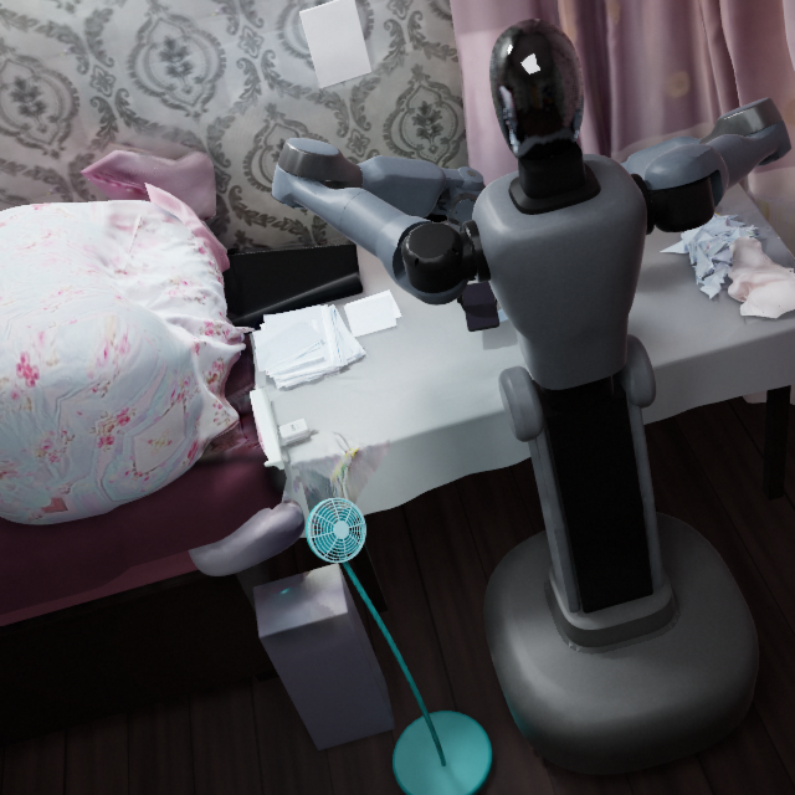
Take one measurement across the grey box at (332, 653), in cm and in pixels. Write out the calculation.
Physical span ≈ 21.9 cm
Opposite edges: (279, 675), (368, 640)
Apparent span = sqrt((368 - 279)^2 + (675 - 640)^2) = 96 px
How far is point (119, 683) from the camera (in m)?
2.57
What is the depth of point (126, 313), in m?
2.09
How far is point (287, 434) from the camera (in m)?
2.26
